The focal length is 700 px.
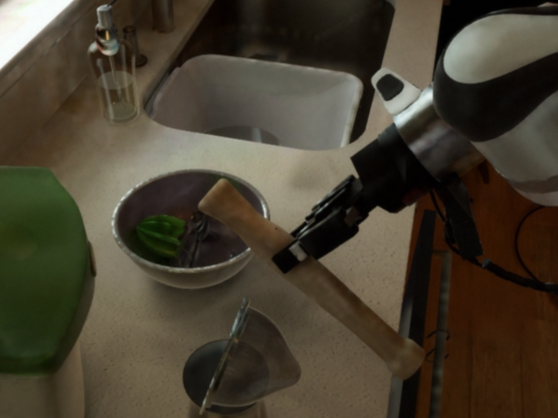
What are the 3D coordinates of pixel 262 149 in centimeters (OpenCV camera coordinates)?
(-2.8, -9.7, 114.2)

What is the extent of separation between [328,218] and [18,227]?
0.292m

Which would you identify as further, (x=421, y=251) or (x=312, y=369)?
(x=421, y=251)

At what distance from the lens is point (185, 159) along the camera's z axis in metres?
1.115

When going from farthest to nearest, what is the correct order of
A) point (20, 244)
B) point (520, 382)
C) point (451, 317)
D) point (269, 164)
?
point (451, 317) → point (520, 382) → point (269, 164) → point (20, 244)

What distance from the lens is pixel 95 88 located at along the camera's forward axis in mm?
1266

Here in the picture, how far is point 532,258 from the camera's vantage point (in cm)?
227.5

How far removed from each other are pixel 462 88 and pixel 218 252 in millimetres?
527

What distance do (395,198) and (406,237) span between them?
344 mm

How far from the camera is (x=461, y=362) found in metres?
1.954

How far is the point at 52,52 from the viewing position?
3.814ft

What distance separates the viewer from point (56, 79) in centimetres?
119.1

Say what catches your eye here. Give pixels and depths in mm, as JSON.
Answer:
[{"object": "utensil", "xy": [197, 219], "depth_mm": 981}, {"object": "soap dispenser", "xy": [120, 87], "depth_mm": 1140}, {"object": "cone strainer", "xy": [252, 353], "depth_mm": 553}]

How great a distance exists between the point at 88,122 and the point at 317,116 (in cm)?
48.6

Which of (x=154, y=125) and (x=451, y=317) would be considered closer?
(x=154, y=125)

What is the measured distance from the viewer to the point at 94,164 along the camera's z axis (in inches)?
43.22

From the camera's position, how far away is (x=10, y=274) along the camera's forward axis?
0.618 meters

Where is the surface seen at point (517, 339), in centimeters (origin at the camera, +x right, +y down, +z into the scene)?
(68.8, 37.7, 202.1)
